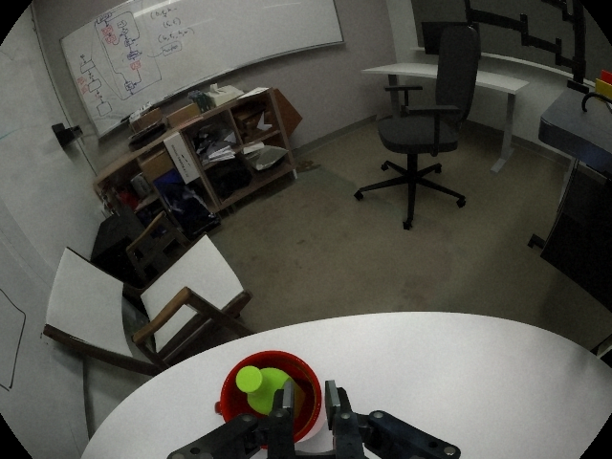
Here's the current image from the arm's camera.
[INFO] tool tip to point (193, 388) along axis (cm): 11.2
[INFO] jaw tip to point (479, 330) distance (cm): 22.8
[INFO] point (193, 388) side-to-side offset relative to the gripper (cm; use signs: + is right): -15.4
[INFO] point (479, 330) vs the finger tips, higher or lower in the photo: higher
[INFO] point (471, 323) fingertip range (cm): 22.6
